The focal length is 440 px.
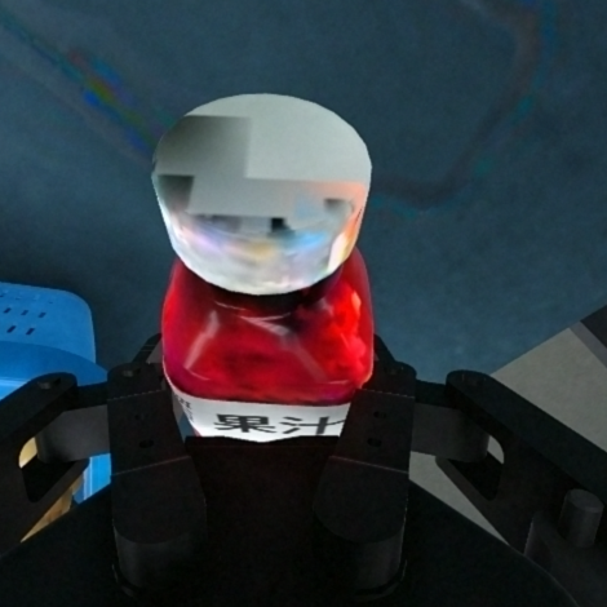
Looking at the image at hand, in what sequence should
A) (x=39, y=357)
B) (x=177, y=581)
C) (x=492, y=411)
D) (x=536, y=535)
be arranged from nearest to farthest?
(x=177, y=581) → (x=536, y=535) → (x=492, y=411) → (x=39, y=357)

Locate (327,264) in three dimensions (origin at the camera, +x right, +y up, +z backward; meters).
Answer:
(0.004, 0.007, -0.078)

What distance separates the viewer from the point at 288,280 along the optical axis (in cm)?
7.6

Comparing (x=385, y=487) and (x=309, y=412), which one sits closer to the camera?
(x=385, y=487)

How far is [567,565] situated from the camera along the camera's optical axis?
6.9 centimetres

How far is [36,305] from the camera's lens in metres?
0.199

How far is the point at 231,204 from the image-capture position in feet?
0.224

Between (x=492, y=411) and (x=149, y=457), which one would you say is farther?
(x=492, y=411)

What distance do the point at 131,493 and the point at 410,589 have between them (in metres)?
0.039

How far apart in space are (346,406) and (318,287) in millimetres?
37

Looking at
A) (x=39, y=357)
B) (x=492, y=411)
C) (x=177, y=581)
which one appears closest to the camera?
(x=177, y=581)

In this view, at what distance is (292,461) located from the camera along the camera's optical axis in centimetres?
7.9

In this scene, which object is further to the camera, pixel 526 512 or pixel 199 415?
pixel 199 415

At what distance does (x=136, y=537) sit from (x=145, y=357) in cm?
8.2

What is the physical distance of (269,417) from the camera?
0.114 m

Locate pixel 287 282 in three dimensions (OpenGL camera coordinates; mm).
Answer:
(-3, 4, -76)

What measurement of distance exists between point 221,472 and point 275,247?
0.040 meters

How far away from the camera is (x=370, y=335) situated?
0.105 m

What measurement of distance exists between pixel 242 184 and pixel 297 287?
0.020 m

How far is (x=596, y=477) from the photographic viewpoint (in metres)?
0.077

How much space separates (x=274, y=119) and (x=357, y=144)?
1.6 cm

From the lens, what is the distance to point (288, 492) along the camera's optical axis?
7.1 centimetres

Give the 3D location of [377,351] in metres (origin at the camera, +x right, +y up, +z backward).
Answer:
(0.022, -0.015, -0.135)
